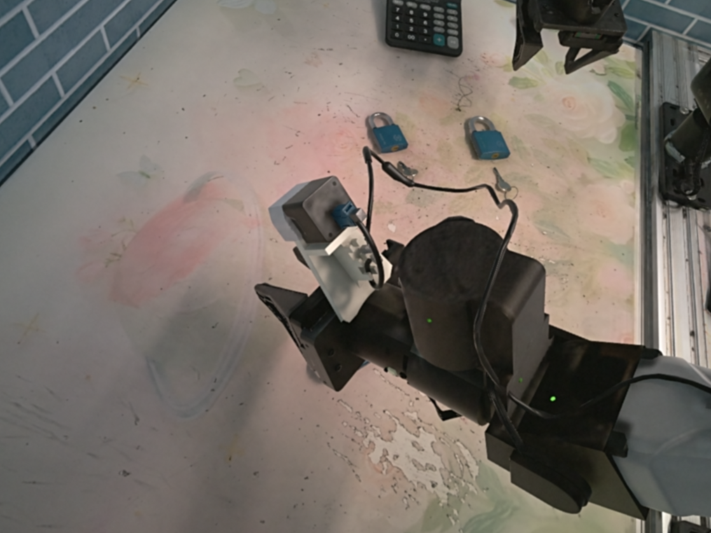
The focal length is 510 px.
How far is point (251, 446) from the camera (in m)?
0.45
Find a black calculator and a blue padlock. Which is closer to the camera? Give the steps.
Black calculator: pixel (429, 17), depth: about 79.2 cm
Blue padlock: pixel (495, 144), depth: about 68.4 cm
Compare the depths: 68.4 < 79.2
Answer: blue padlock
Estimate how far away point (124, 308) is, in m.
0.49
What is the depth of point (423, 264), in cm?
26.5
